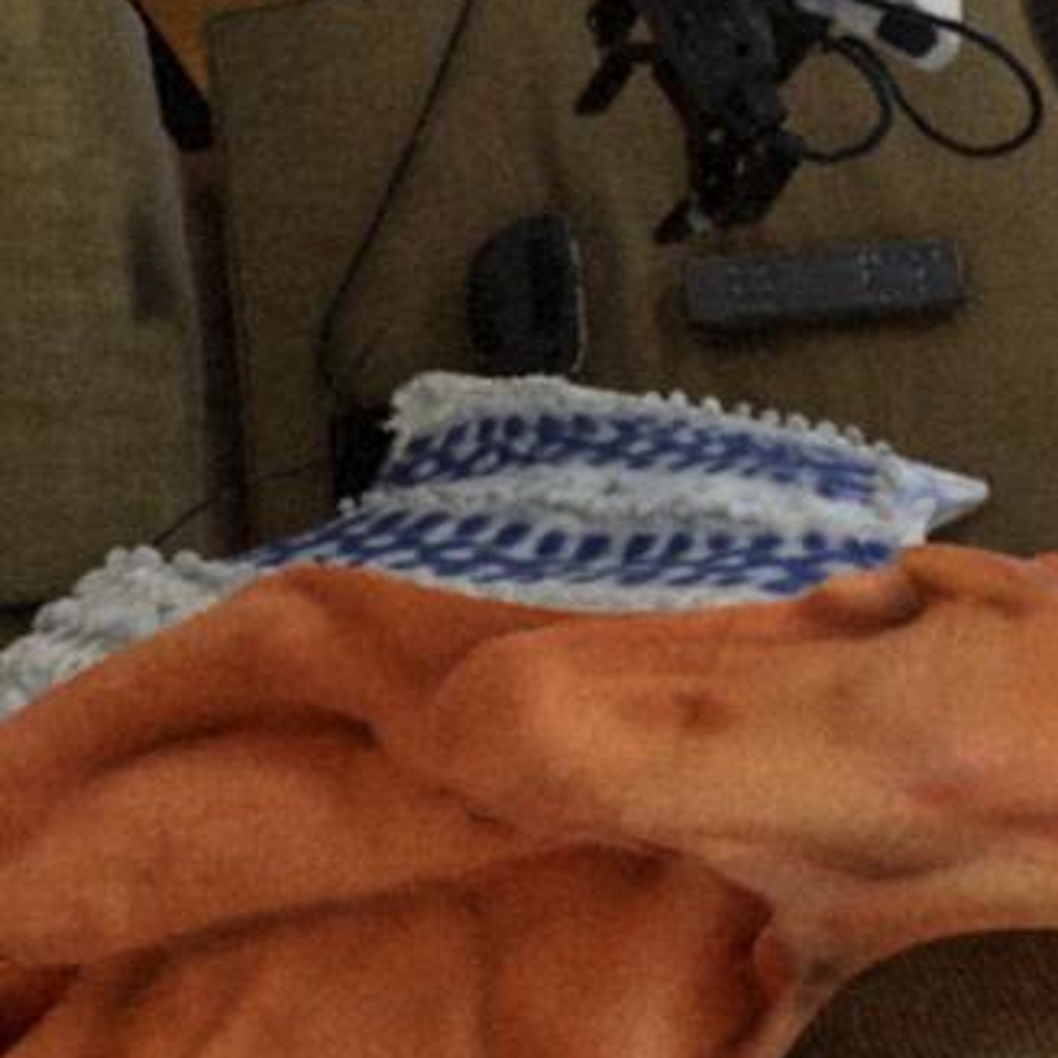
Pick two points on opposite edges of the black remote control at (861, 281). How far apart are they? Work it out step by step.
Real size ≈ 18.0 cm
Edge pixels: (682, 296), (960, 273)
Apparent size = √((960 − 682)² + (296 − 273)²) = 279 px
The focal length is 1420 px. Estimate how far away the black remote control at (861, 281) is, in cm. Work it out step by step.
Distance from the camera = focal length × real size ÷ apparent size = 1420 × 18.0 ÷ 279 = 91.6 cm
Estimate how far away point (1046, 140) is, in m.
0.97
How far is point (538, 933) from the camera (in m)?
0.44
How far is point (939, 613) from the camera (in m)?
0.42
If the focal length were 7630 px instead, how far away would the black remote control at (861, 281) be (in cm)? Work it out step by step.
Distance from the camera = focal length × real size ÷ apparent size = 7630 × 18.0 ÷ 279 = 492.3 cm
